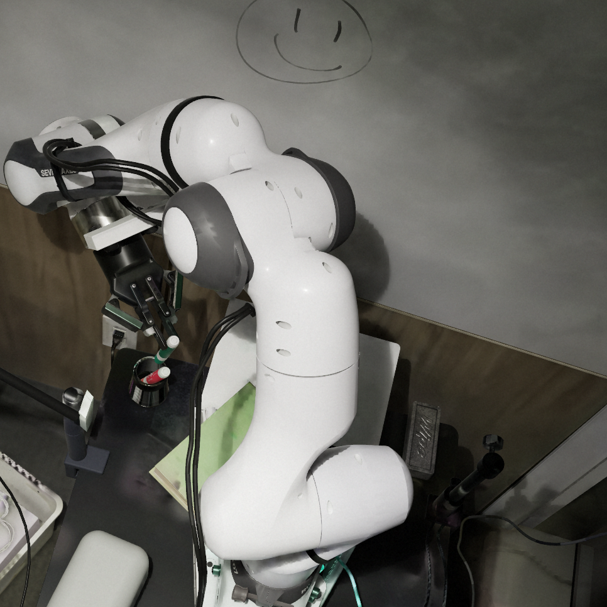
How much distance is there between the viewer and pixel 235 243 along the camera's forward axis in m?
0.905

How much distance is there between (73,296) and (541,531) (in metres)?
1.437

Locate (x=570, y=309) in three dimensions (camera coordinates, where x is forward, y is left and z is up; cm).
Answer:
(164.7, -47.4, -1.1)

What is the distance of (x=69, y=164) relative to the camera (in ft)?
3.256

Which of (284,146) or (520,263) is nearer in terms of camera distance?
(284,146)

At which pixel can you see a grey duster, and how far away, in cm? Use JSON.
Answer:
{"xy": [418, 425], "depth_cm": 154.5}

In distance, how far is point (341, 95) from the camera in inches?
53.17

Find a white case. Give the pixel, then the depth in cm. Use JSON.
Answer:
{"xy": [95, 585], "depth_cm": 125.1}

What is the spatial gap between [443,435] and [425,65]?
63.5 centimetres

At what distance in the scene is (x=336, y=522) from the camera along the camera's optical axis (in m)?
1.016

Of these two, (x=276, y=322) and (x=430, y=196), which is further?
(x=430, y=196)

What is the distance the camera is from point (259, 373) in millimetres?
968

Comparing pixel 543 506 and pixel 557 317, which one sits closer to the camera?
pixel 557 317

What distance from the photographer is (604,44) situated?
1172 mm

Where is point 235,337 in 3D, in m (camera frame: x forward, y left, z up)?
(1.526, 0.112, -0.057)

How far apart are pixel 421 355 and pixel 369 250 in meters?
0.352

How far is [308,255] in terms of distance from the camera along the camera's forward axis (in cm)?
93.0

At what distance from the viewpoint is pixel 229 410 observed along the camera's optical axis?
56.50 inches

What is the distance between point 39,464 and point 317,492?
1556 millimetres
